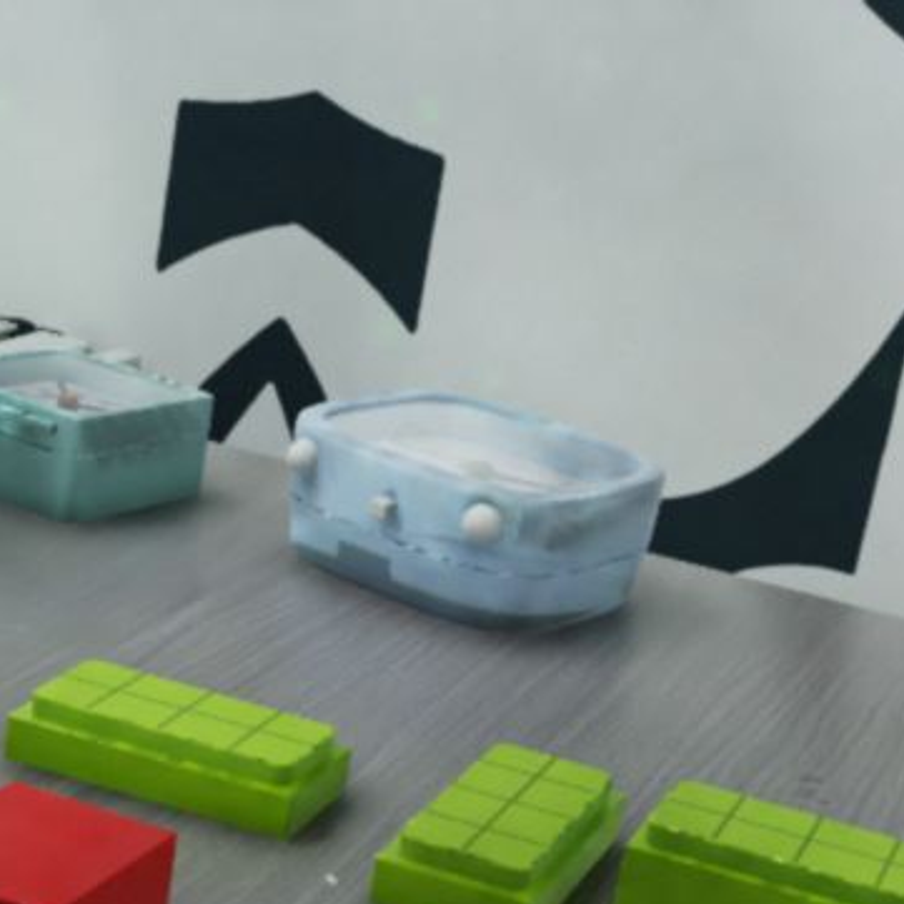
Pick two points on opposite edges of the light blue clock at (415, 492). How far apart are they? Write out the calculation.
Actual span ~ 10.2 cm
Endpoints: (288, 450), (640, 567)
Apparent span = sqrt((640 - 288)**2 + (567 - 450)**2) = 371 px
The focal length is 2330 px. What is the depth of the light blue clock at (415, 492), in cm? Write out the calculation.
Depth = focal length * actual span / apparent span = 2330 * 10.2 / 371 = 64.1 cm
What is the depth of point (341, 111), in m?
0.784
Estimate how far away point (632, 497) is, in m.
0.627
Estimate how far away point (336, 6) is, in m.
0.775
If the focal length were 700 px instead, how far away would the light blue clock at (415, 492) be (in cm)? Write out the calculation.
Depth = focal length * actual span / apparent span = 700 * 10.2 / 371 = 19.2 cm
